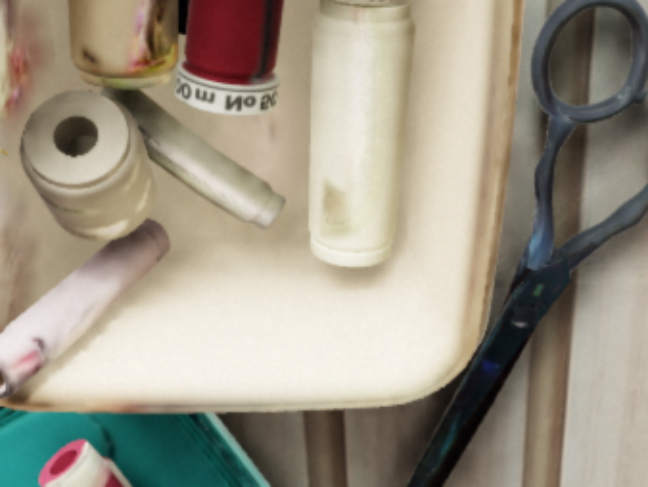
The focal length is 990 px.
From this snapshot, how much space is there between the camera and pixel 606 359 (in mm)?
247

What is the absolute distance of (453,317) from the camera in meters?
0.18

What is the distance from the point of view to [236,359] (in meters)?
0.20

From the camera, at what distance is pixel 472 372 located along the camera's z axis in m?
0.24

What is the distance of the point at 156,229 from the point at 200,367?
0.04 meters

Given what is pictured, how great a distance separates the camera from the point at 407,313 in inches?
7.97

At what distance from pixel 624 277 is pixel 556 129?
45 millimetres

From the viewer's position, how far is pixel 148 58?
0.19 metres

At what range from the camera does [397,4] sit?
0.630 ft

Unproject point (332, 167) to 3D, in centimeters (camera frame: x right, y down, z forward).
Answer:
(0.2, -1.5, 20.3)

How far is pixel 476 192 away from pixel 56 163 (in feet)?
0.25

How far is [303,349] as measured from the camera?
198 mm

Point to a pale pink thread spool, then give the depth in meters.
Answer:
[66, 307], 0.193 meters

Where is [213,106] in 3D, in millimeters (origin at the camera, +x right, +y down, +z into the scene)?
(-20, -25, 185)

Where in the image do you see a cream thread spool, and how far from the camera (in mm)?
[369,140], 199 mm
